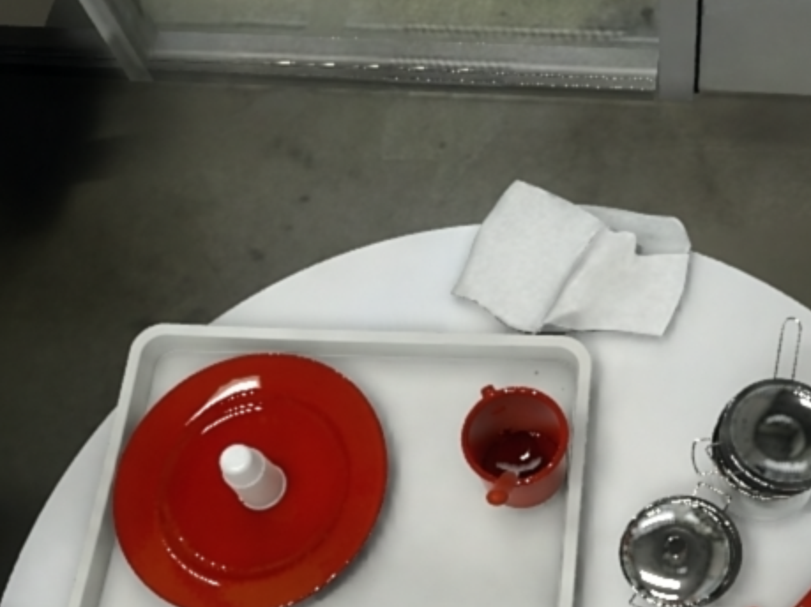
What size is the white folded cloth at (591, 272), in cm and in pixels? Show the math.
True size ~ 21.2 cm
Opposite edges: (471, 244), (681, 294)
Apparent size = sqrt((681 - 471)**2 + (294 - 244)**2) = 216 px
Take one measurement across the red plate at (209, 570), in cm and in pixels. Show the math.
True size ~ 25.7 cm
Opposite edges: (114, 486), (386, 486)
Apparent size = 386 - 114 = 272 px
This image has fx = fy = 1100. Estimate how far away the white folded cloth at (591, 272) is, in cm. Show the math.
Distance from the camera = focal length * true size / apparent size = 1100 * 21.2 / 216 = 108.0 cm
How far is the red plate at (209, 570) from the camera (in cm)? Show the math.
Distance from the camera = focal length * true size / apparent size = 1100 * 25.7 / 272 = 103.9 cm
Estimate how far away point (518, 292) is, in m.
1.055
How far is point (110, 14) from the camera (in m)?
2.047
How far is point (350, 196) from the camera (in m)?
2.053
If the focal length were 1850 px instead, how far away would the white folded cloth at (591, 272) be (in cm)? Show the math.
Distance from the camera = focal length * true size / apparent size = 1850 * 21.2 / 216 = 181.6 cm
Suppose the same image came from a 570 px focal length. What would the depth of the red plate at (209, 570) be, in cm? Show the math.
Distance from the camera = focal length * true size / apparent size = 570 * 25.7 / 272 = 53.9 cm
